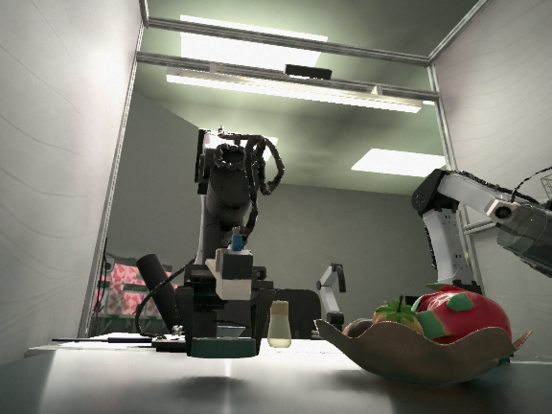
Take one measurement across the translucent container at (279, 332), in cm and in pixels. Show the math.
Actual size: about 7.9 cm
Endpoints: (279, 314), (279, 347)
Size in the image = 347 - 314 = 33 px
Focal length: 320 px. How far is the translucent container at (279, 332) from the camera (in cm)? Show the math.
Distance from the camera = focal length * actual size / size in the image = 320 * 7.9 / 33 = 76.6 cm
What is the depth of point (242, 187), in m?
0.358
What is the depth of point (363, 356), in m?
0.386
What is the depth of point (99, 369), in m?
0.395
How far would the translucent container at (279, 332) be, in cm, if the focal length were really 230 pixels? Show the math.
Distance from the camera = focal length * actual size / size in the image = 230 * 7.9 / 33 = 55.1 cm
